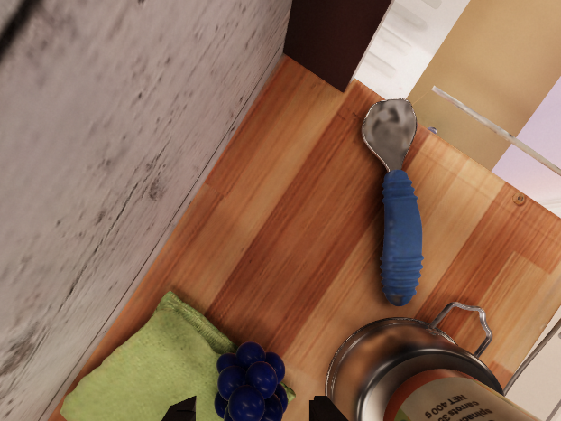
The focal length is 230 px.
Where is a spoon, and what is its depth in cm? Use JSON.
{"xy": [378, 127], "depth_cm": 15.2}
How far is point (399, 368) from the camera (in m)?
0.13
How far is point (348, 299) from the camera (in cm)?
15.6
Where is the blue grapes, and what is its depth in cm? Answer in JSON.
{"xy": [239, 397], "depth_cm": 11.3}
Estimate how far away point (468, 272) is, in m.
0.16
